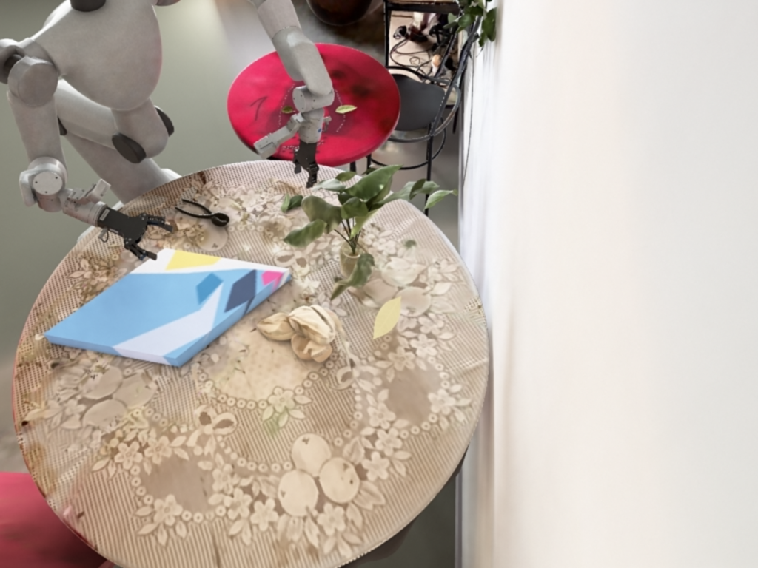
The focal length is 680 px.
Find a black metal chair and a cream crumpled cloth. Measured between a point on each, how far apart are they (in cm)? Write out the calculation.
Black metal chair: at (424, 106), depth ≈ 252.7 cm
Cream crumpled cloth: at (307, 323), depth ≈ 161.2 cm
Difference across the image ≈ 81.9 cm
Depth difference = 252.7 − 161.2 = 91.5 cm
Total distance = √(difference across the image² + depth difference²) = √(81.9² + 91.5²) = 122.8 cm
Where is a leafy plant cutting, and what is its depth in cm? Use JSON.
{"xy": [372, 192], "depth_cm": 150.1}
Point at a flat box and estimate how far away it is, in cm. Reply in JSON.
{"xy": [197, 312], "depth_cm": 165.7}
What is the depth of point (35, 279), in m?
2.726
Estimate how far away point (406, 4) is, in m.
2.597
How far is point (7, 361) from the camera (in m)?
2.534
